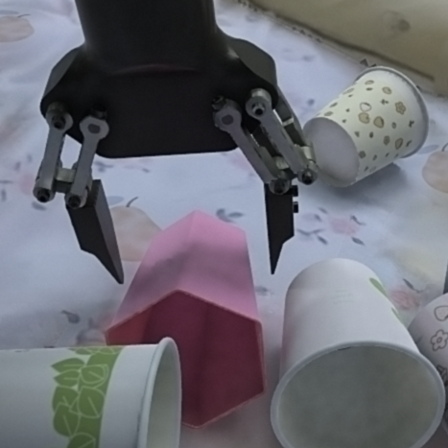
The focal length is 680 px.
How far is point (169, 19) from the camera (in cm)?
23.0
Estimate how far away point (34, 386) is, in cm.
22.9
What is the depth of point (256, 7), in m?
0.74
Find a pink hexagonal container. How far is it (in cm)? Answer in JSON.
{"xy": [212, 335], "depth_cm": 35.0}
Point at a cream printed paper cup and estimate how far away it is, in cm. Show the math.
Pixel: (352, 150)
Edges: (347, 88), (384, 166)
Size in the image = sqrt((384 - 347)^2 + (166 - 88)^2) = 86 px
Actual size: about 6.0 cm
Distance from the camera = focal length * actual size / size in the image = 680 * 6.0 / 86 = 47.4 cm
